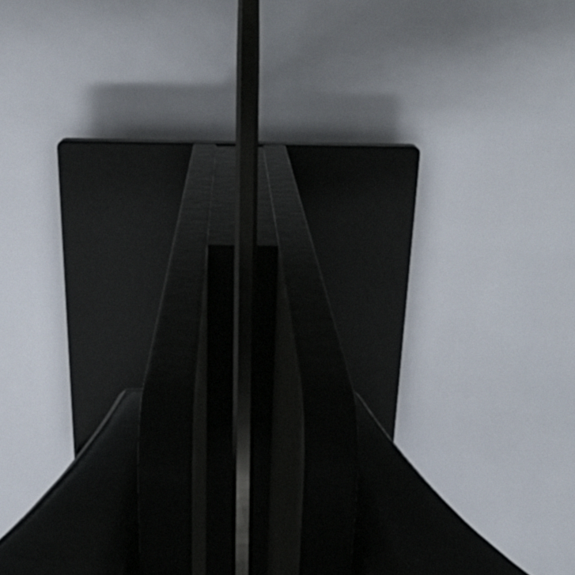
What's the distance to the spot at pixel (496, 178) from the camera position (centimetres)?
That's 21 cm.
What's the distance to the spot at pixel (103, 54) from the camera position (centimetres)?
That's 20 cm.
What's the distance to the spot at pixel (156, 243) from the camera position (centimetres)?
That's 19 cm.
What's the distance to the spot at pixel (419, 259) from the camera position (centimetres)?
That's 22 cm.
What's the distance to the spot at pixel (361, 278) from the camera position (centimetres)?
That's 20 cm.
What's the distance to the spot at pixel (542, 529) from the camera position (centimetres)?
That's 25 cm.
